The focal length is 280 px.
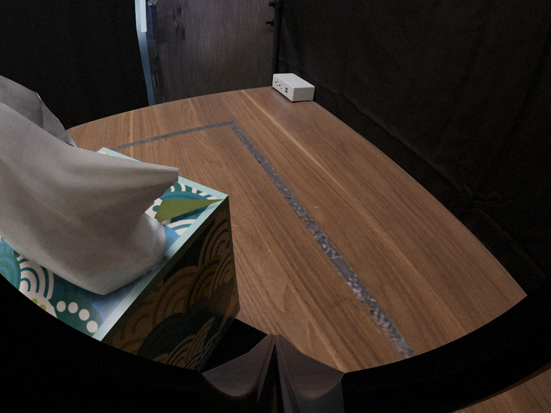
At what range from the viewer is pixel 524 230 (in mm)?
317

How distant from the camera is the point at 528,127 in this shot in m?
0.275

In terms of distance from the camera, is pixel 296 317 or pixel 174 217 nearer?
pixel 174 217

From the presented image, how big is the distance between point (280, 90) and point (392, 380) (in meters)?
0.862

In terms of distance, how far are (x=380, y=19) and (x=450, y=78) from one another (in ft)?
0.650

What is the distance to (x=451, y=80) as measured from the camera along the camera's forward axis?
1.224ft

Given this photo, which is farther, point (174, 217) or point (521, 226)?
point (521, 226)

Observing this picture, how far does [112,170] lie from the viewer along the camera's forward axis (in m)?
0.061

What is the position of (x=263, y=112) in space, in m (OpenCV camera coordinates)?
(-0.031, -0.244, 0.697)

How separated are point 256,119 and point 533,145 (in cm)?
58.5

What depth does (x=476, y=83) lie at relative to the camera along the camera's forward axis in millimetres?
335

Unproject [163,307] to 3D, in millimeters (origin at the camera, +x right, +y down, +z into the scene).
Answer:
(-49, 44, 110)

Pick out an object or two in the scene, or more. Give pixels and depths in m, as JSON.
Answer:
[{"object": "white power socket box", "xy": [289, 87], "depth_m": 0.741}, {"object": "white tissue", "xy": [43, 175], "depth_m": 0.056}]

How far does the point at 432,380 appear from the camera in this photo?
2.7 cm

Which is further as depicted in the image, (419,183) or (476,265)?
(419,183)

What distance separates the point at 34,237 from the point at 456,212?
22.13 inches

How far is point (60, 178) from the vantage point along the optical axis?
58 mm

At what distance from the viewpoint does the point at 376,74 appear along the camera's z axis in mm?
519
